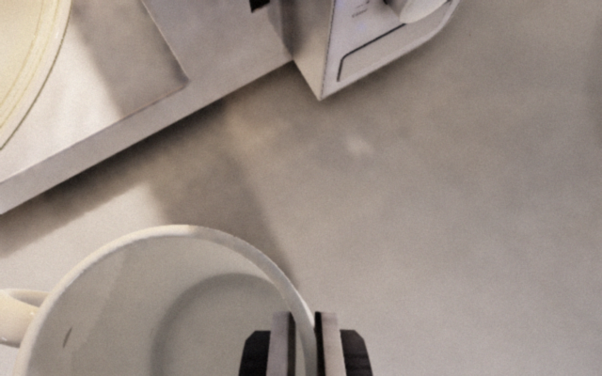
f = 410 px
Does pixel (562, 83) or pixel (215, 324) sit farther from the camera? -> Pixel (562, 83)
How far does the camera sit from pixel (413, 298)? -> 215 mm
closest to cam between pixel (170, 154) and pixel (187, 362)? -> Pixel (187, 362)
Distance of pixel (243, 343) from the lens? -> 190 mm
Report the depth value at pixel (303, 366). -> 185 mm
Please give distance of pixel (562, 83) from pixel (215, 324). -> 232 mm
